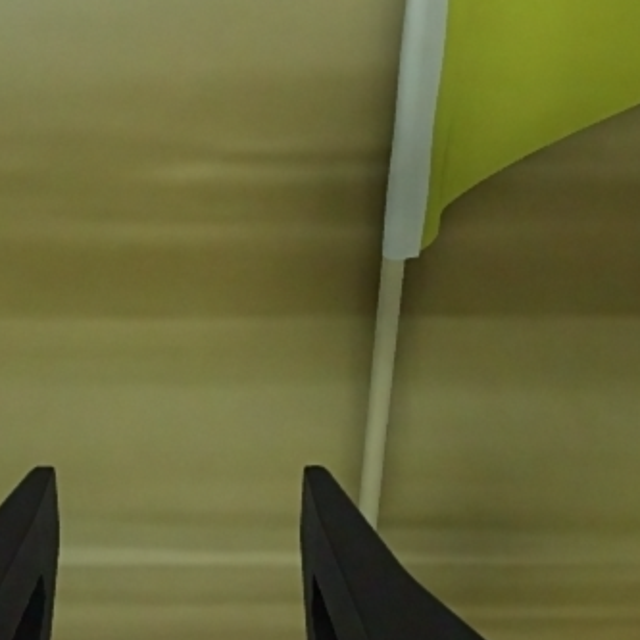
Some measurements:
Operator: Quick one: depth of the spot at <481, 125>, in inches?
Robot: 9.7
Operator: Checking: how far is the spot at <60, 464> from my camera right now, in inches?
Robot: 11.4
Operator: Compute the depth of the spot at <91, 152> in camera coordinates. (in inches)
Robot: 9.6
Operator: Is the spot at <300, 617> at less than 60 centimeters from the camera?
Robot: Yes.
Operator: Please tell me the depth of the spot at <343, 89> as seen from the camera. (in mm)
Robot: 242
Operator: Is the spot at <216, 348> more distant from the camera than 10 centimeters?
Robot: Yes.
